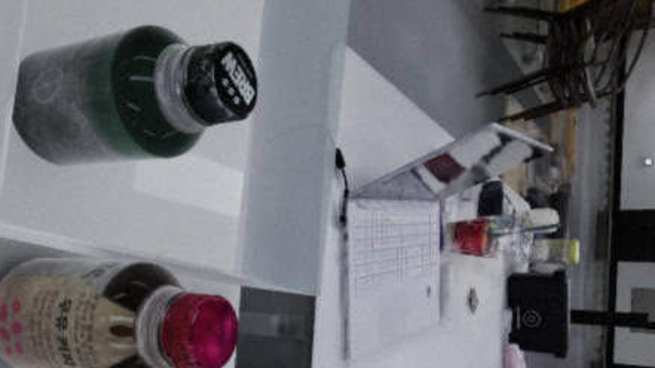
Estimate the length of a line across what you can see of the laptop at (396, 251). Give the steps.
Physical size ~ 32.6 cm
Opposite edges: (344, 330), (478, 129)
Apparent size = sqrt((478 - 344)**2 + (330 - 129)**2) = 242 px
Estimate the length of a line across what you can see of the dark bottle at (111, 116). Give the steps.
Physical size ~ 6.2 cm
Opposite edges: (95, 37), (121, 163)
Apparent size = sqrt((121 - 95)**2 + (163 - 37)**2) = 129 px
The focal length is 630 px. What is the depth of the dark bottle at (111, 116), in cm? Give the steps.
Distance from the camera = focal length * physical size / apparent size = 630 * 6.2 / 129 = 30.3 cm
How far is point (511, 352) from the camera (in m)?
1.653
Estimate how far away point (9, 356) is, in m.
0.332
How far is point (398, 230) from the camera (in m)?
1.030
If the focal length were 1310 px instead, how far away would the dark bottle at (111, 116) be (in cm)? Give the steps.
Distance from the camera = focal length * physical size / apparent size = 1310 * 6.2 / 129 = 63.0 cm
